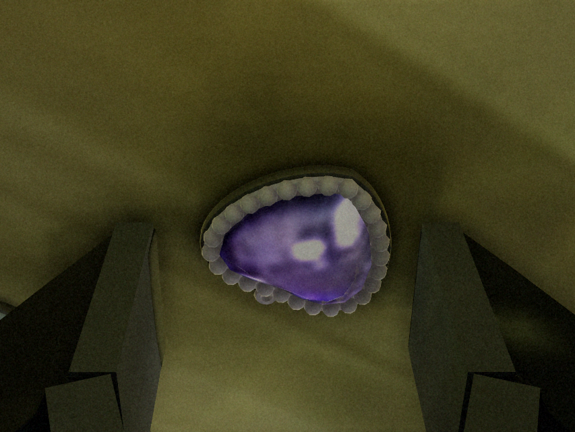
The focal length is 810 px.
What's the additional depth of the spot at pixel (253,309) compared with the spot at pixel (123,129), in centimetres? Roughly is fine. Reply in plain English.
Roughly 3 cm farther from the camera.
What is the depth value of the spot at pixel (553,115), in centimetres? Roughly is fine. Reply in plain English.
Its depth is about 13 cm.
Say whether the purple pendant at (331,221) is located less than 18 cm from the camera that shot this. Yes or no?
yes
